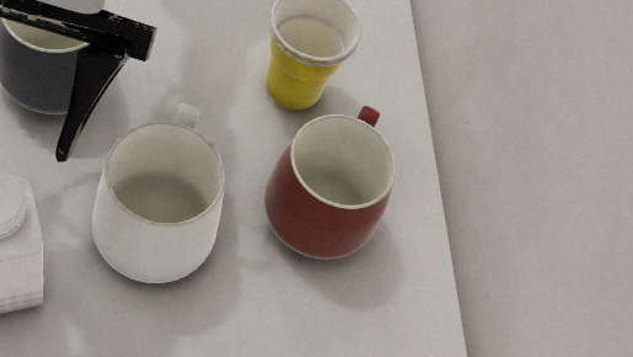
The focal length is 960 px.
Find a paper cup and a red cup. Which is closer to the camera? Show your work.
Paper cup: pixel (320, 28), depth: about 80.6 cm
Red cup: pixel (332, 209), depth: about 68.1 cm
Comparison: 68.1 < 80.6
Answer: red cup
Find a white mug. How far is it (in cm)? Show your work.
Pixel: (181, 214)
Edge pixels: (143, 281), (178, 104)
Apparent size = sqrt((178 - 143)^2 + (281 - 104)^2) = 180 px
Real size: about 13.1 cm
Depth = focal length * real size / apparent size = 960 * 13.1 / 180 = 69.9 cm
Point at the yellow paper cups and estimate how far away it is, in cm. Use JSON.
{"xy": [293, 73], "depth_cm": 76.9}
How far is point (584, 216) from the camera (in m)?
0.59
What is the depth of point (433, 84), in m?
0.85
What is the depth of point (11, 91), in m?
0.75
